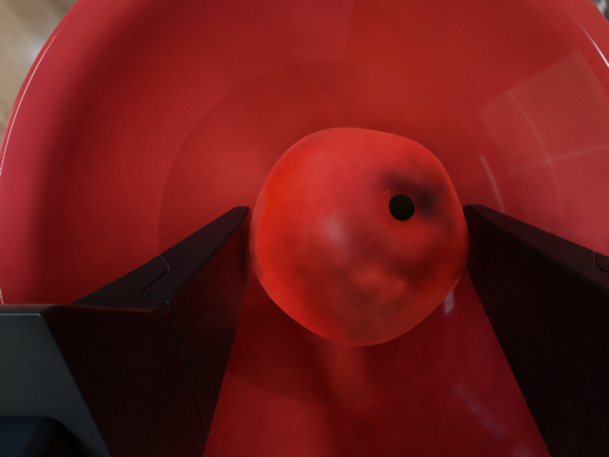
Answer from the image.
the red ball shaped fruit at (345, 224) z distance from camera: 0.082m
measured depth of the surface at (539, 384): 0.078m
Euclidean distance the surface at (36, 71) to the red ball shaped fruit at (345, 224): 0.074m
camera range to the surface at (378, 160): 0.087m
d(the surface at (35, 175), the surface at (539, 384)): 0.115m
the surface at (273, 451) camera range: 0.115m
